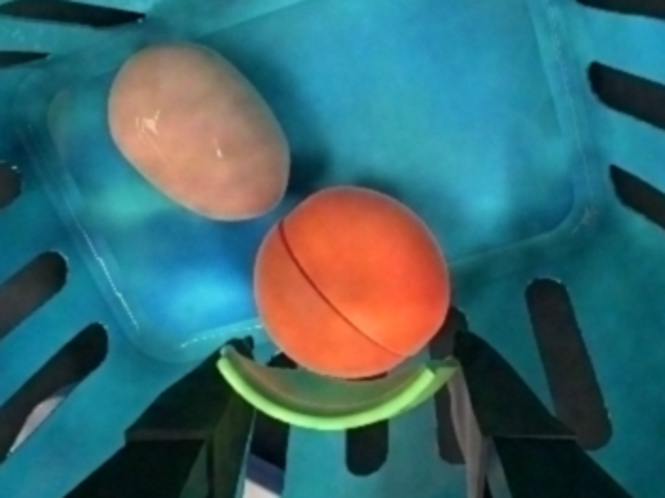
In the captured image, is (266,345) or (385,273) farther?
(266,345)

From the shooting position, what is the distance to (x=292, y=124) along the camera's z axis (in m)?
0.26

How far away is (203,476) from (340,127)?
0.16m

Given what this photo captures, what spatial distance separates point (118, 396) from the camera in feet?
0.90

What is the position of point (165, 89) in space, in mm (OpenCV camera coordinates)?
(-45, -43, 213)

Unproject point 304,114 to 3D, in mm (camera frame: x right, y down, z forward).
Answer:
(-9, -44, 254)

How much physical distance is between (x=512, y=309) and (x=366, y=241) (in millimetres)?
64

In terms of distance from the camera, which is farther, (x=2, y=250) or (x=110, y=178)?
(x=110, y=178)

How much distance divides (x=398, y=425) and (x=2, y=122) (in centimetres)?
15.9

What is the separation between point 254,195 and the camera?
0.23 meters

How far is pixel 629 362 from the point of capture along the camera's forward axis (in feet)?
0.69

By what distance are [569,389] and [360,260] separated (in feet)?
0.40

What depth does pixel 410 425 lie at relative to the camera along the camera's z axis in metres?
0.23

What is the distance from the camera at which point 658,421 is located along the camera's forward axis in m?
0.19

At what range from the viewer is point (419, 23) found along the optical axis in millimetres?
238

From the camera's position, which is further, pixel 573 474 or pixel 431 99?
pixel 431 99

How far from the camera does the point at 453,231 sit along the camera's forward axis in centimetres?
26.4

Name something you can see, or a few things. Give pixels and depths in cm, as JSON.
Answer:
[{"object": "green toy", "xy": [332, 411], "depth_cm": 9.1}, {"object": "orange fruit", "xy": [334, 336], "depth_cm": 21.8}, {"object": "egg", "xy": [201, 137], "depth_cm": 21.6}]
